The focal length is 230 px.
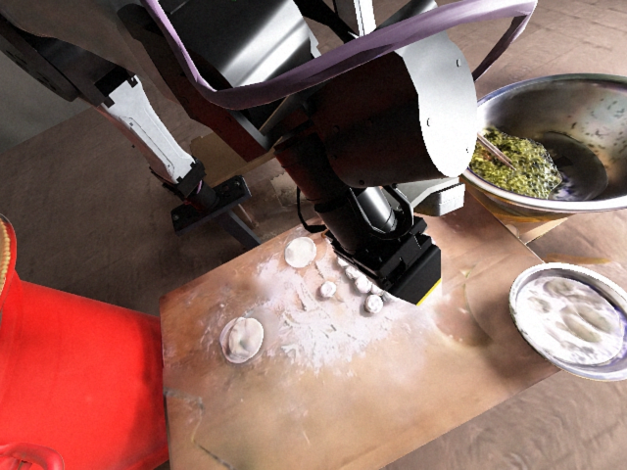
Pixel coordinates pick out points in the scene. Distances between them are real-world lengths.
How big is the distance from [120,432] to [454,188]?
0.640 metres

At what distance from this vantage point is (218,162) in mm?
741

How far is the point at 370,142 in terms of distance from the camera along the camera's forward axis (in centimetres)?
10.8

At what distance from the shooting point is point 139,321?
1.791ft

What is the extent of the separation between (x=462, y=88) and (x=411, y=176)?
46 mm

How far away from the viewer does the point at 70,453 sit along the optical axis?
1.120 feet

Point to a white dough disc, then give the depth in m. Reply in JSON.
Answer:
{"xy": [303, 254], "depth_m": 0.484}

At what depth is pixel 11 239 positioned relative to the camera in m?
0.329

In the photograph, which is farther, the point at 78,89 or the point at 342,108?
the point at 78,89

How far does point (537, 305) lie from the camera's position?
33.9 cm

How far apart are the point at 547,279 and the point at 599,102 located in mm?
385

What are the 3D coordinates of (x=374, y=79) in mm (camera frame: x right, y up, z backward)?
(24, 61, -90)

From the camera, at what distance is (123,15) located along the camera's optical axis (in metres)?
0.114

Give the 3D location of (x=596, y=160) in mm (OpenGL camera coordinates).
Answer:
(550, 146, -433)

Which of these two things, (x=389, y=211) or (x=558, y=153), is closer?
(x=389, y=211)

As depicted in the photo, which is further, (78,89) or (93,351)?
(93,351)

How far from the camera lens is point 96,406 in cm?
37.7

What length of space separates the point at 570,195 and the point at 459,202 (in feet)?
1.385
